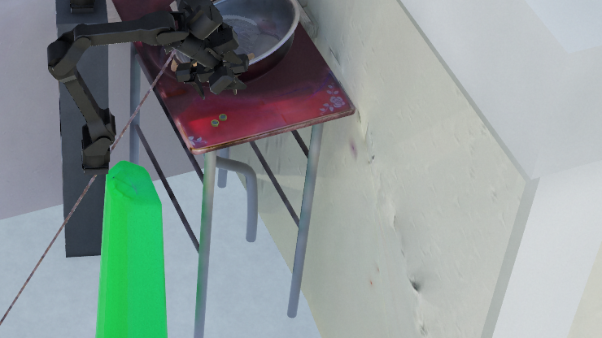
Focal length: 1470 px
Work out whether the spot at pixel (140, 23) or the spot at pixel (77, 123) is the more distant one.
spot at pixel (77, 123)
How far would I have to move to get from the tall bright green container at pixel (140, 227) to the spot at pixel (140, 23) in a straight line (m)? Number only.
0.81
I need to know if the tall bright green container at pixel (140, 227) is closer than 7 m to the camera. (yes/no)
Yes.
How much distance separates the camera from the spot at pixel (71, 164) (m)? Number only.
4.48
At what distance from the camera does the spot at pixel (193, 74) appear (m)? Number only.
3.79
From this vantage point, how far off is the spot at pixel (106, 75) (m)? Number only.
4.24
